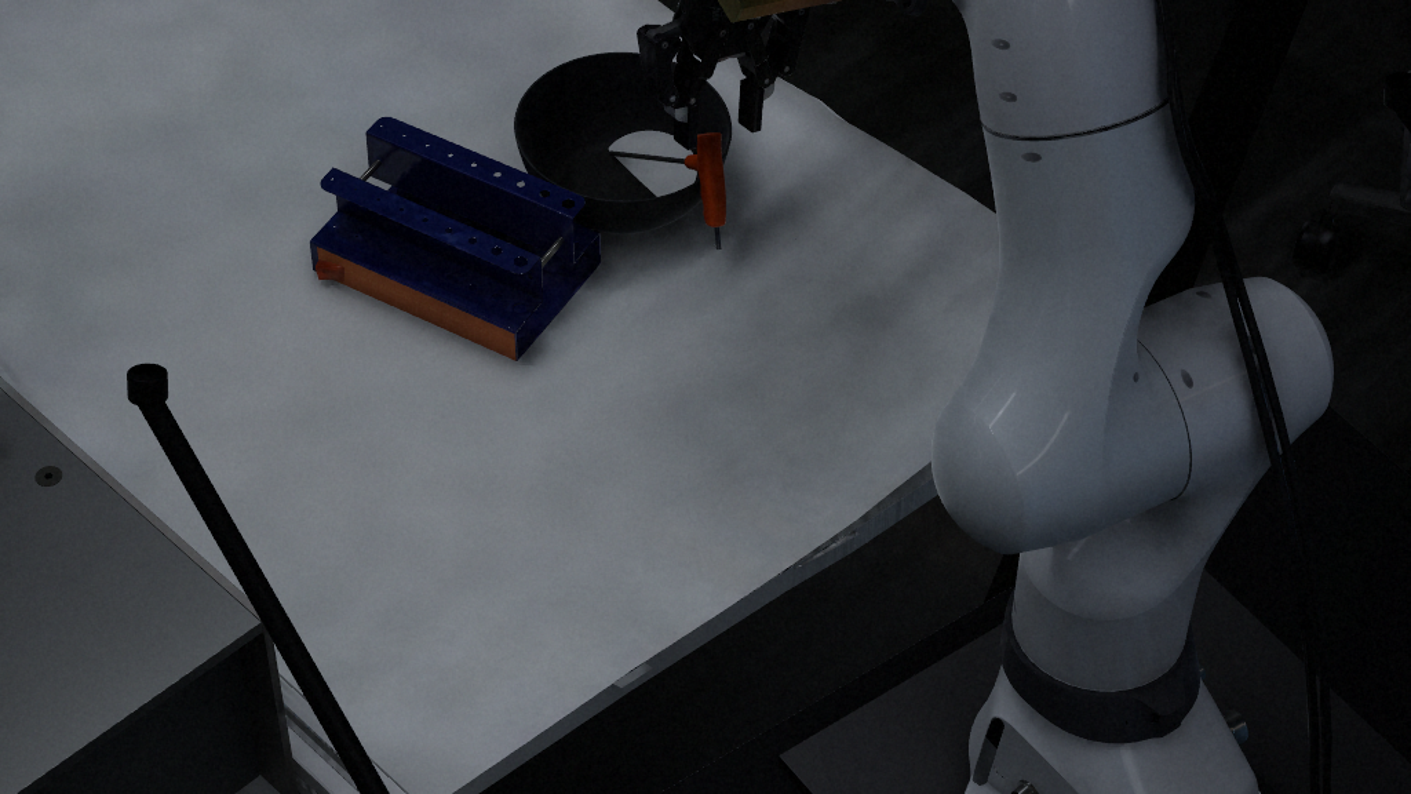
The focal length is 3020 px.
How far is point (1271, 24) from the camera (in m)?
3.876
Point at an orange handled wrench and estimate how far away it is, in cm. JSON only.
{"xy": [706, 161], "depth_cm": 231.4}
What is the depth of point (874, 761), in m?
2.015
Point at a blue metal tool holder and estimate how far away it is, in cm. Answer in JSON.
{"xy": [474, 230], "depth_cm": 227.2}
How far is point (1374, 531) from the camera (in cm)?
216.4
